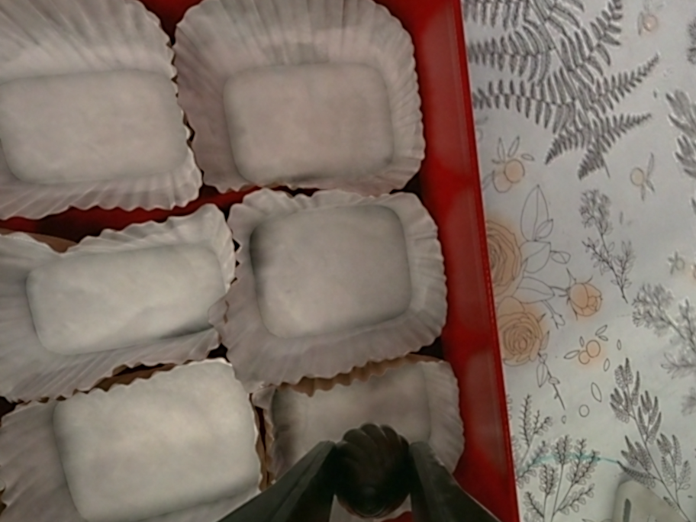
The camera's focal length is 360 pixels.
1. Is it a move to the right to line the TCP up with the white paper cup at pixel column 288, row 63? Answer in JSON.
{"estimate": false}
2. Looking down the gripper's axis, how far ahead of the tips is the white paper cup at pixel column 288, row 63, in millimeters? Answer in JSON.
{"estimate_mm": 96}
